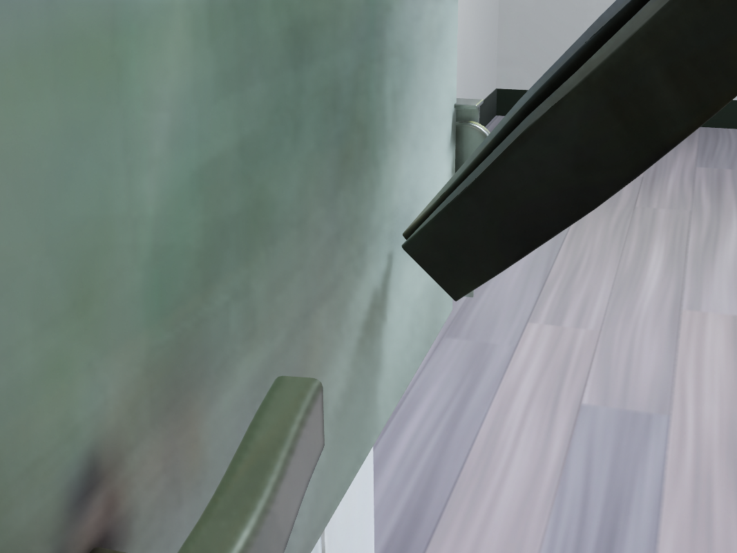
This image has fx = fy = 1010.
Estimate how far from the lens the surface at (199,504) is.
Roughly 145 mm.
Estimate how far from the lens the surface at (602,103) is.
Roughly 191 mm.
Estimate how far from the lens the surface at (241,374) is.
Roughly 155 mm.
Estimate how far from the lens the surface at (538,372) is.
Roughly 1875 mm.
